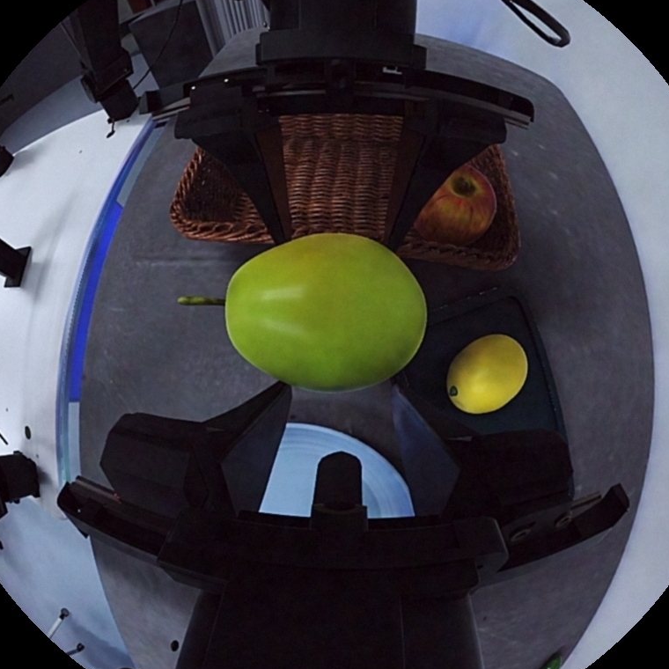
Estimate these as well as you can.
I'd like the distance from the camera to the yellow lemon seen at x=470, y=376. Roughly 7.3 in from the viewpoint.
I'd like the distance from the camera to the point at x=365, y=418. Roughly 9.1 in from the viewpoint.
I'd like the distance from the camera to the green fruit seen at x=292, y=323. Roughly 3.7 in from the viewpoint.
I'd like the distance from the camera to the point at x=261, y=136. Roughly 3.7 in from the viewpoint.
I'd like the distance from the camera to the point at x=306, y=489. Roughly 8.5 in from the viewpoint.
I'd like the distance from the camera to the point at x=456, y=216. Roughly 7.4 in from the viewpoint.
